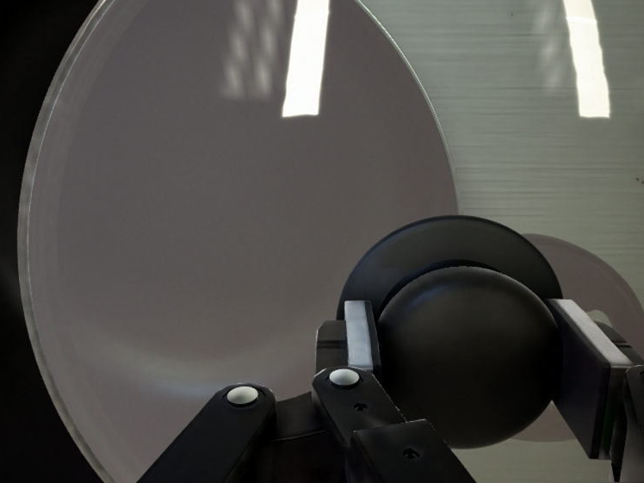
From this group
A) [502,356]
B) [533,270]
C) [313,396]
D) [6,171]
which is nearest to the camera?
[313,396]

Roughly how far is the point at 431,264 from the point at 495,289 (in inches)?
0.89

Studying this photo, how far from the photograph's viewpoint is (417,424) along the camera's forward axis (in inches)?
3.88

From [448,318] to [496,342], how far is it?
0.038ft

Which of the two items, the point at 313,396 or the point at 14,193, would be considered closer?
the point at 313,396

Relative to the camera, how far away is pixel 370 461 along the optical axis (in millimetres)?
90

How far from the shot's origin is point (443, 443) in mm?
94

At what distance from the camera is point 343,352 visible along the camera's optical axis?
141 millimetres

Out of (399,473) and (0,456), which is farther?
(0,456)

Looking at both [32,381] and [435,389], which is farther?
[32,381]

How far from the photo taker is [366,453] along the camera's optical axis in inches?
3.62

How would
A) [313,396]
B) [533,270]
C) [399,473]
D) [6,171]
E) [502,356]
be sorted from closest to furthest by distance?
[399,473] → [313,396] → [502,356] → [533,270] → [6,171]

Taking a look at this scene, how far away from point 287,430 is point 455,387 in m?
0.047

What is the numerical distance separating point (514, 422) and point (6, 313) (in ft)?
0.921

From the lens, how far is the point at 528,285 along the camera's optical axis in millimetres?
164

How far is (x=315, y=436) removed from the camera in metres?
0.114

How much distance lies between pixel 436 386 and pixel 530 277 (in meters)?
0.040

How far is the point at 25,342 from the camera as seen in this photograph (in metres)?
0.339

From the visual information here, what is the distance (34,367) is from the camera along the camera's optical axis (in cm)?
33.6

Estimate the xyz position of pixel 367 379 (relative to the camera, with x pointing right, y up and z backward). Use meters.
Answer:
(0.008, -0.026, -0.120)

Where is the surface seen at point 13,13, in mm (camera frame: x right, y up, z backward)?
(-139, 103, -292)

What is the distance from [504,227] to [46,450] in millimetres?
243

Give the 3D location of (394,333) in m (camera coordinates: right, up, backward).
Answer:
(0.016, -0.021, -0.145)
